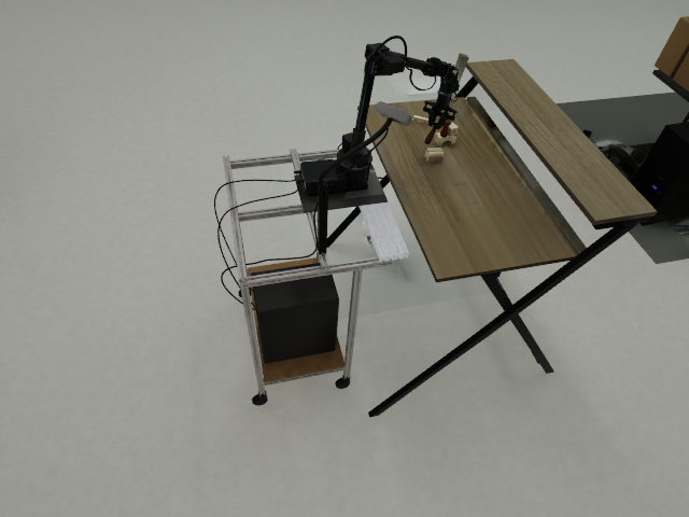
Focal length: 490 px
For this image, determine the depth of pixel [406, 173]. 1.51 m.
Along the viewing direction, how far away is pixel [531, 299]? 1.39 m.
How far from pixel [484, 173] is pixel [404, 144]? 0.27 m.
